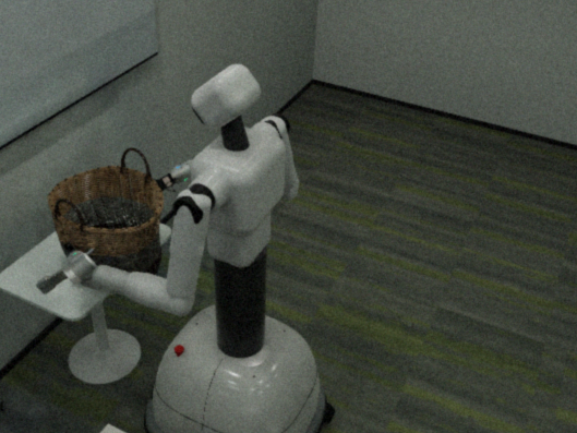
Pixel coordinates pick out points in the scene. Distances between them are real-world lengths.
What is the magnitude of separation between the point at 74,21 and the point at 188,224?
1203 millimetres

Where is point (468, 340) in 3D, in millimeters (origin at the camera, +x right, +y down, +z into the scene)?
(816, 564, 3043)

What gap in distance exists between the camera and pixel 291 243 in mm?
3536

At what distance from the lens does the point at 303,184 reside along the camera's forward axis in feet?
13.060

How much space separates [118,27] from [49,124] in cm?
50.5

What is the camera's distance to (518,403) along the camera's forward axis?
277.8 cm

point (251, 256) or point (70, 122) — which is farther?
point (70, 122)

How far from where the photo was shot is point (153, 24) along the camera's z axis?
9.715ft

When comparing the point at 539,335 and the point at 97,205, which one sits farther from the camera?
the point at 539,335

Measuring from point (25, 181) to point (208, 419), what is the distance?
44.41 inches

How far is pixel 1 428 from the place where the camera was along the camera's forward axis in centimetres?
257.2

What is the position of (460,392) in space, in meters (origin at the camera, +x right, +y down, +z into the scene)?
(0.721, 0.734, 2.809)

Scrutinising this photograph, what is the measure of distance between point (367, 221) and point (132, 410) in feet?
5.457

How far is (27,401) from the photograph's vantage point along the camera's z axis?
2672 mm

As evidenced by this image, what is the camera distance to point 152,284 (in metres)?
1.876

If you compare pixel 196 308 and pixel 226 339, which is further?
pixel 196 308

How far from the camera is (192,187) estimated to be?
5.770ft
